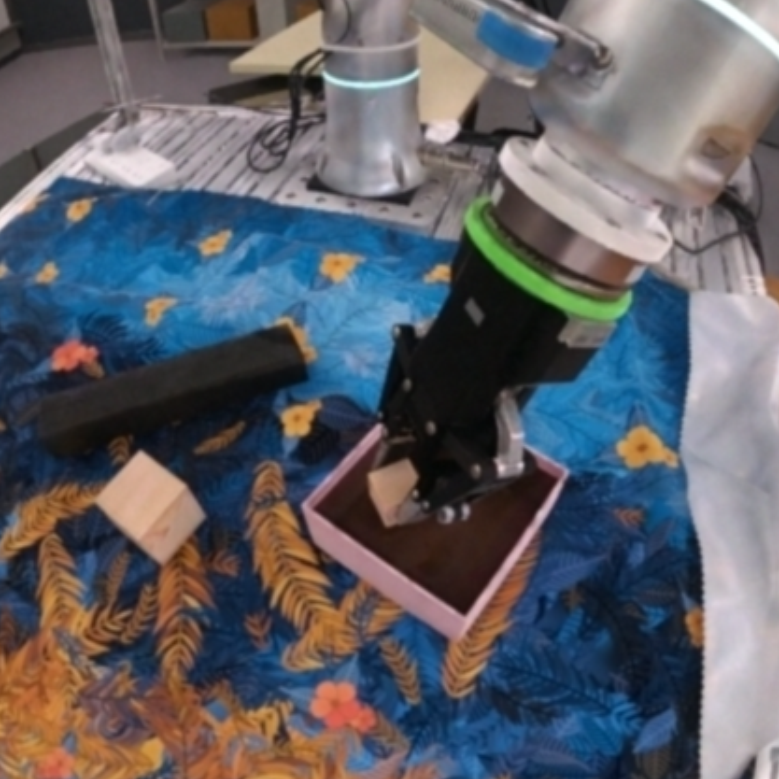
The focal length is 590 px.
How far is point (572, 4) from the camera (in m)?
0.192
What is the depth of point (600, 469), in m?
0.517
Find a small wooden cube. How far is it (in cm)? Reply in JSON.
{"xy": [393, 481], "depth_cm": 38.8}
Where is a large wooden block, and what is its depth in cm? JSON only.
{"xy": [141, 482], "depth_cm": 44.0}
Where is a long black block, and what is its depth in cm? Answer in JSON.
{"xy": [62, 426], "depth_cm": 49.1}
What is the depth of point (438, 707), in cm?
39.0
